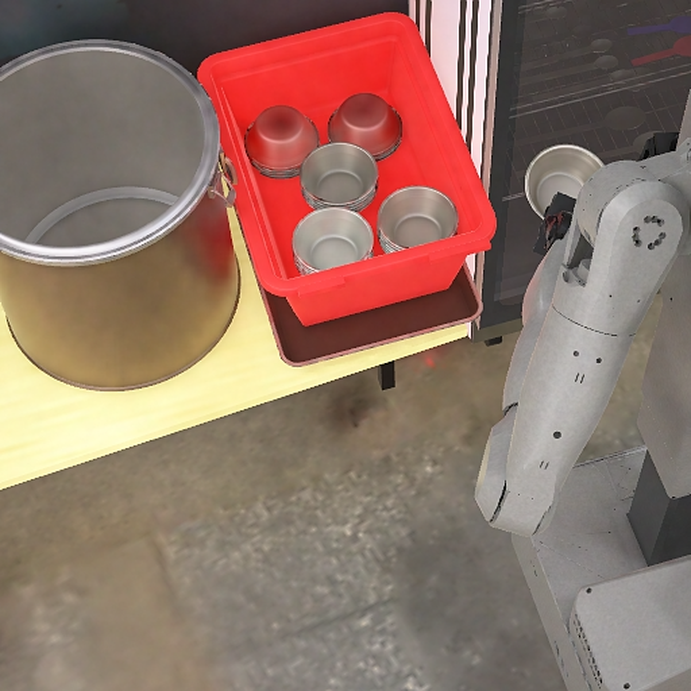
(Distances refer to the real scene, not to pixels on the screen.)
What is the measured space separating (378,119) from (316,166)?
6.19 inches

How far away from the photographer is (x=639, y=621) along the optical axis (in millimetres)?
2667

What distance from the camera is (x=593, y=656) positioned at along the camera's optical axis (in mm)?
2698

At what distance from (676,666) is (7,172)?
4.840ft

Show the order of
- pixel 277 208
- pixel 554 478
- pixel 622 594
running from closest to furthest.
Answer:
pixel 554 478 < pixel 622 594 < pixel 277 208

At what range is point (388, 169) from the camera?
3020mm

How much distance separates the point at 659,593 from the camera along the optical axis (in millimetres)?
2662

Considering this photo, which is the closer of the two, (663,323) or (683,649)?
(663,323)

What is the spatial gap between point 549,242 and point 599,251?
45.1 cm

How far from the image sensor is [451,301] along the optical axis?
9.706 feet

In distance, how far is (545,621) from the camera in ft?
9.813

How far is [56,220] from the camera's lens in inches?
120.22

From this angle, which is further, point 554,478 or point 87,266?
point 87,266

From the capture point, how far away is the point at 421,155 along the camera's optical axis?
9.807 feet

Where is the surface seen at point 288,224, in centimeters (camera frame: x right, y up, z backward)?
(-10.9, 23.0, -296.2)

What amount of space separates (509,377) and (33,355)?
3.522 feet

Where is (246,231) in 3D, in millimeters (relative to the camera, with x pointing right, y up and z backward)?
(-176, 203, -2761)

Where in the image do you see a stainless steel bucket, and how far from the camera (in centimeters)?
[136, 142], 294.0 centimeters
